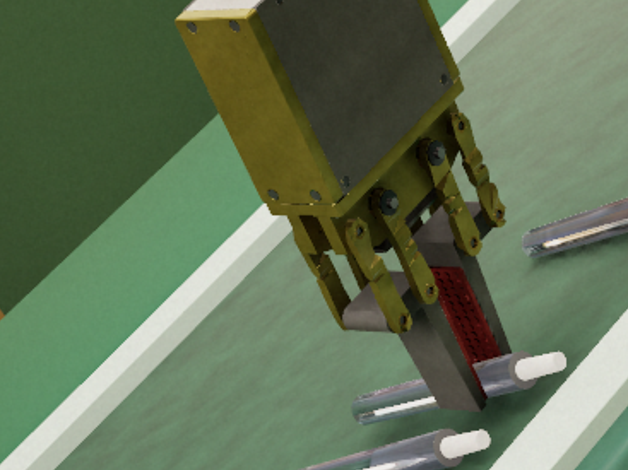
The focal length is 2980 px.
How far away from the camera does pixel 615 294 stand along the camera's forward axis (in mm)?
1276

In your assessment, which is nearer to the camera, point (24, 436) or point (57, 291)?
point (24, 436)

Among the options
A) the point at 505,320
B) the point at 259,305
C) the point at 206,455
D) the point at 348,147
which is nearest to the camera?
the point at 348,147

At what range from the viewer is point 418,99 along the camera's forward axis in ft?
3.913

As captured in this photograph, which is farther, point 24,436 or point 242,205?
point 242,205

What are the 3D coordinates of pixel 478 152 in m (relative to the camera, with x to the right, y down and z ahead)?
(0.068, -0.034, 1.226)

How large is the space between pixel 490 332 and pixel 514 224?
0.227 m

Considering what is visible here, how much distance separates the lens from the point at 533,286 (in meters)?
1.360

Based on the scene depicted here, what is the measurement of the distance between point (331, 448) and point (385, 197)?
0.642 feet

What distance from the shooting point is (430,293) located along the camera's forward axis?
120.8 cm

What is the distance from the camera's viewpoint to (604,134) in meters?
1.500

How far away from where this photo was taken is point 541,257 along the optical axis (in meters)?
1.389

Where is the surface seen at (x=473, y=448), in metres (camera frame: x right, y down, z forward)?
(0.064, 0.086, 1.200)

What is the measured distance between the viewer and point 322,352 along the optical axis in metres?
1.484

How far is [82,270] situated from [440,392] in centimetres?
78.5

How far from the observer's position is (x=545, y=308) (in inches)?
52.00

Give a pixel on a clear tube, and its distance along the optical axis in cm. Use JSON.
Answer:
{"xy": [519, 375], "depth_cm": 122.6}

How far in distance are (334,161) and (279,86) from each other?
42mm
